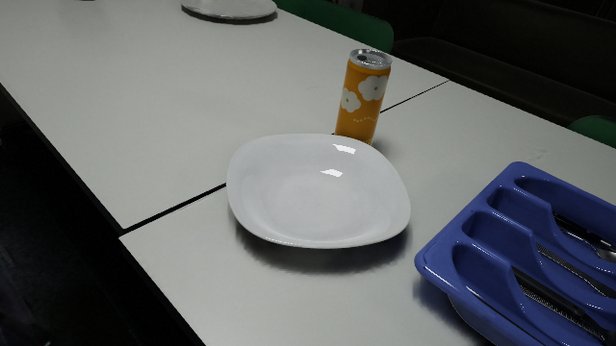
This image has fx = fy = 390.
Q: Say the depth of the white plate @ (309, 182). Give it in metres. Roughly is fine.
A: 0.52 meters
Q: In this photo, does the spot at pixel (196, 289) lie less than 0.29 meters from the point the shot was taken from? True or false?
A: False
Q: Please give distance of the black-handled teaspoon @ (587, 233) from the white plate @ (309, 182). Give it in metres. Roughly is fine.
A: 0.35 meters
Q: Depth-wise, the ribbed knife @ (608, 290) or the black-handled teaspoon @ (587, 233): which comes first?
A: The ribbed knife
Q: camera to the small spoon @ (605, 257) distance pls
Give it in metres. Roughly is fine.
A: 0.47 meters
